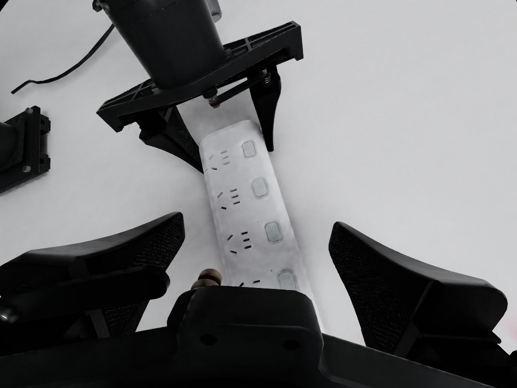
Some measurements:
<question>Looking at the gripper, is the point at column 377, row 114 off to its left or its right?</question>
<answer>right</answer>
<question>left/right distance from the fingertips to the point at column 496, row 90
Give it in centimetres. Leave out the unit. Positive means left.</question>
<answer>-21.6</answer>
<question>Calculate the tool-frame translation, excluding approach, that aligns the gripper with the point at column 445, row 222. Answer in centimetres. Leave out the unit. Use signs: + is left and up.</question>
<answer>[-16.0, -1.3]</answer>
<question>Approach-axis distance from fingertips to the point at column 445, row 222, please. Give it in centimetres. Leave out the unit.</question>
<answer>3.6</answer>
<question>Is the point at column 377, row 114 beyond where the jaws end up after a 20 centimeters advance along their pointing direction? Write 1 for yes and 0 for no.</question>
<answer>0</answer>
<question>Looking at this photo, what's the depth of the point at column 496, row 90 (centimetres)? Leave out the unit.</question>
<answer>17.1</answer>
